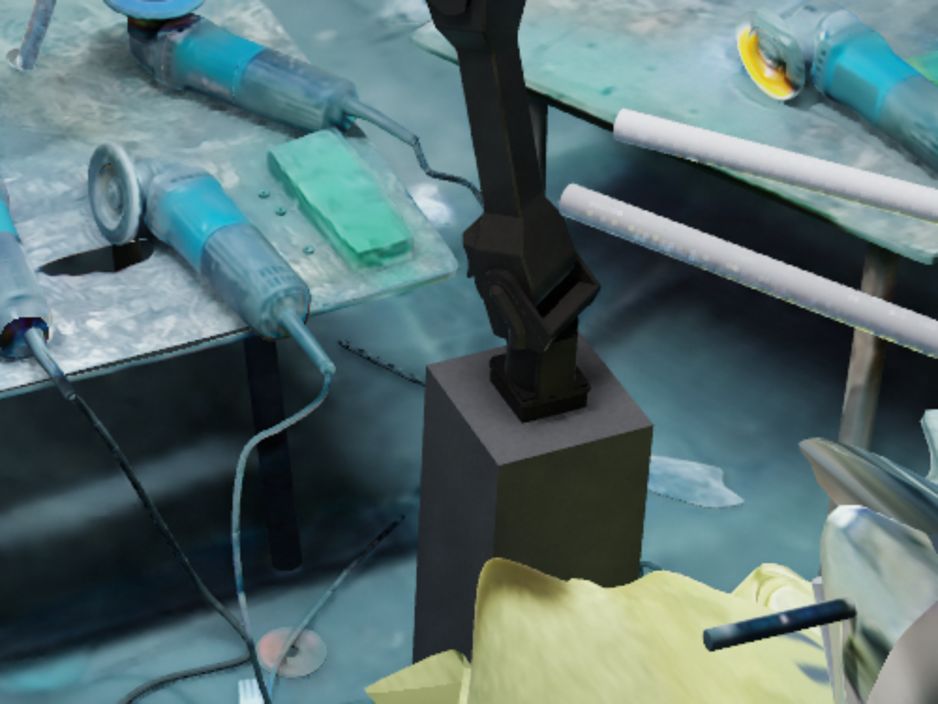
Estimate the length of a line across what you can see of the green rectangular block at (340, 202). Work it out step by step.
Actual span ≈ 7.6 cm
Edge pixels: (311, 226), (375, 175)
Apparent span = √((375 - 311)² + (226 - 175)²) = 82 px
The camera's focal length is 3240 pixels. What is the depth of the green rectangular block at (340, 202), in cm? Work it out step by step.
Distance from the camera = focal length · actual span / apparent span = 3240 · 7.6 / 82 = 300.3 cm
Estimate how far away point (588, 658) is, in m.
2.368
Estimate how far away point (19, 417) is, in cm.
321.9
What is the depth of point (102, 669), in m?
2.941
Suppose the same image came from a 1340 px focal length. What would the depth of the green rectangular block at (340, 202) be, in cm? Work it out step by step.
Distance from the camera = focal length · actual span / apparent span = 1340 · 7.6 / 82 = 124.2 cm
